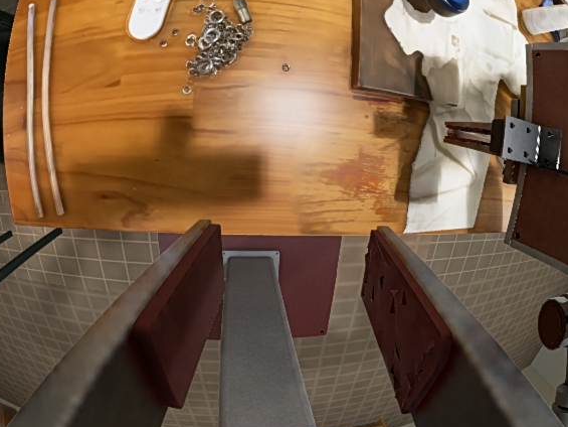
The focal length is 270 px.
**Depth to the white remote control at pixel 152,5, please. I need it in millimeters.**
Measured from the camera, the white remote control at pixel 152,5 is 196 millimeters away.

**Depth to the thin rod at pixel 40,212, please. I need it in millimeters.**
Measured from the camera, the thin rod at pixel 40,212 is 251 millimeters away.

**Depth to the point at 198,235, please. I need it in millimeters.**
Measured from the camera, the point at 198,235 is 63 millimeters away.

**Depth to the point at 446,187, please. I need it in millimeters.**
Measured from the camera, the point at 446,187 is 317 millimeters away.

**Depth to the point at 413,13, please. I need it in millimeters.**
Measured from the camera, the point at 413,13 is 223 millimeters away.

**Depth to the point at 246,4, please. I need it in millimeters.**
Measured from the camera, the point at 246,4 is 218 millimeters away.

